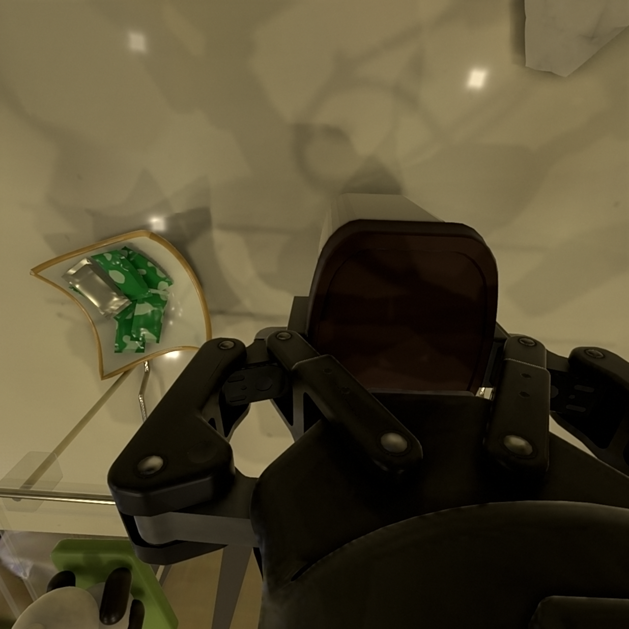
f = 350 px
The z-distance from the camera to the green candy located at (134, 288) is 0.231 m.
The camera is separated from point (398, 363) by 0.133 m.
In camera coordinates, the silver candy located at (77, 276) has a depth of 0.222 m.
Point (154, 554) sits 0.076 m from the camera.
Between point (210, 489) and point (230, 426), the one closer to the camera is point (210, 489).
